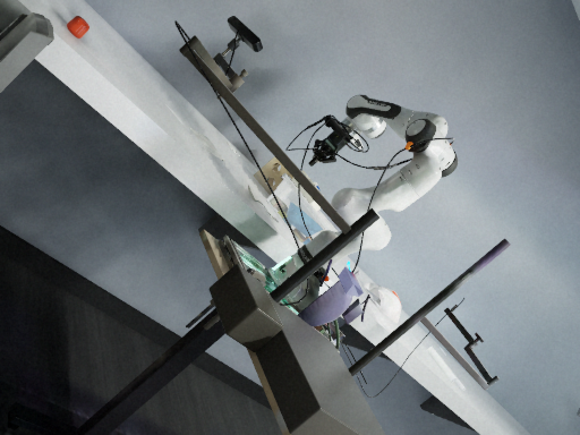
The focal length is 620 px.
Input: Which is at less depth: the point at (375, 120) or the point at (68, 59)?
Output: the point at (68, 59)
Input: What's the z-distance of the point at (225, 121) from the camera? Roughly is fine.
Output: 2.7 m
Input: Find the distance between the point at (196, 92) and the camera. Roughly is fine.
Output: 2.6 m
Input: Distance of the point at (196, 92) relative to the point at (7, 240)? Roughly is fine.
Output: 1.1 m
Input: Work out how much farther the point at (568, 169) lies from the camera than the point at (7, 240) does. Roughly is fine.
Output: 1.0 m
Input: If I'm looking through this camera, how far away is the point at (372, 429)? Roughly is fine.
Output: 1.5 m
